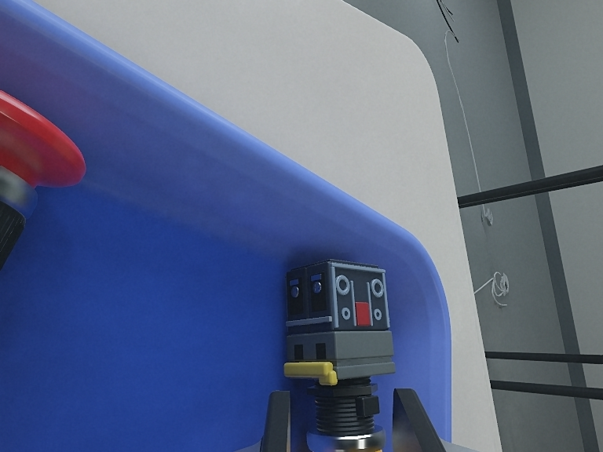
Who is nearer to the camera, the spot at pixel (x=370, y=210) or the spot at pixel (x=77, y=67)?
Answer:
The closer one is the spot at pixel (x=77, y=67).
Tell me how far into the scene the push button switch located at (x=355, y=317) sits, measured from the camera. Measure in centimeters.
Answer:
Roughly 15.6cm.
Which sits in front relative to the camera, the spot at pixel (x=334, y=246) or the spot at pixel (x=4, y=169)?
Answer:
Pretty sure it's the spot at pixel (x=4, y=169).
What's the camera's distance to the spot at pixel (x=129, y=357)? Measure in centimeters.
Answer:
Depth: 12.4cm.
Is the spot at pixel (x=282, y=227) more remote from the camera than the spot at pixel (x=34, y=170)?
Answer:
yes
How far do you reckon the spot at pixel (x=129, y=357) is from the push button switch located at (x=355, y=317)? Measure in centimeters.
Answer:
7.6cm
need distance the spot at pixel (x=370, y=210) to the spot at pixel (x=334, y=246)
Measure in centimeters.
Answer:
It comes to 2.1cm.
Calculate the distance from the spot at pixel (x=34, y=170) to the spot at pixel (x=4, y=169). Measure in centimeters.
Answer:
About 0.7cm apart.
